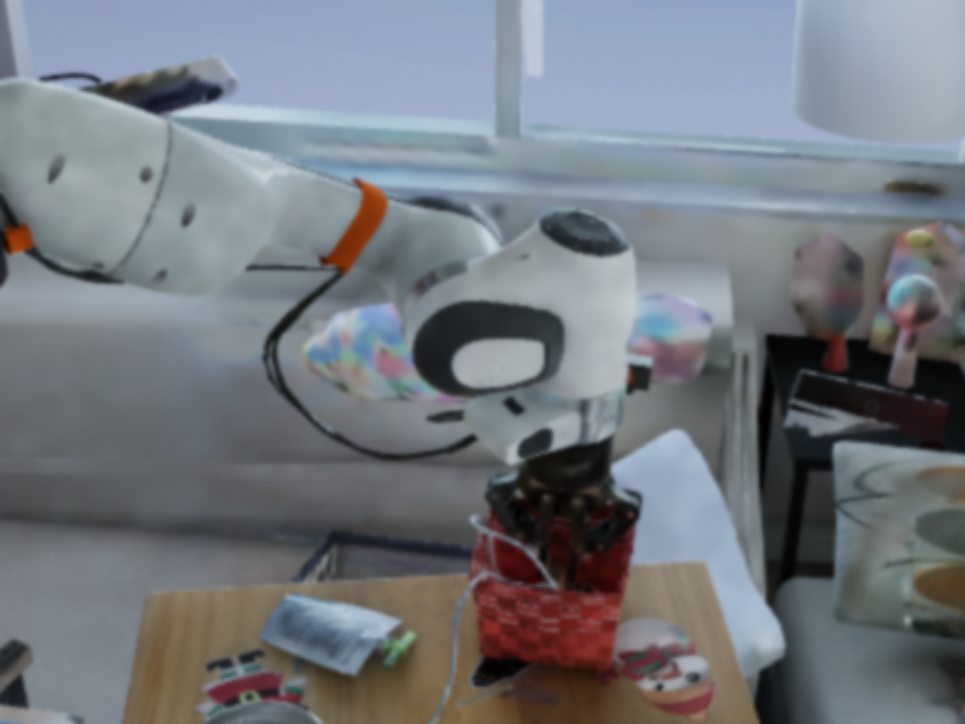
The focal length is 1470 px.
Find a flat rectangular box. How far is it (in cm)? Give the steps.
Pixel: (893, 412)
Edges: (788, 398), (944, 433)
Apparent size = √((944 - 788)² + (433 - 398)²) = 160 px
Physical size ≈ 25.7 cm
Depth = focal length × physical size / apparent size = 1470 × 25.7 / 160 = 236.1 cm
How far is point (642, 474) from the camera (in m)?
2.188
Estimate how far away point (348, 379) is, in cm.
222.0
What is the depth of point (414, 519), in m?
2.470
